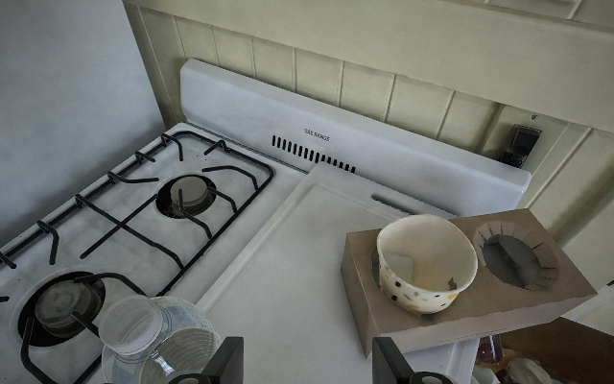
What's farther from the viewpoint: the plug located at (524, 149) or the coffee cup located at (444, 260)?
the plug
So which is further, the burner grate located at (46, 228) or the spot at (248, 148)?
the spot at (248, 148)
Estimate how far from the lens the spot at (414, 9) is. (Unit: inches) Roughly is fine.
around 16 in
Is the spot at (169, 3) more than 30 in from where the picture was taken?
no
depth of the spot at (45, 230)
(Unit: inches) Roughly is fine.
around 19 in
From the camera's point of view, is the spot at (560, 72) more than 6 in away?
yes
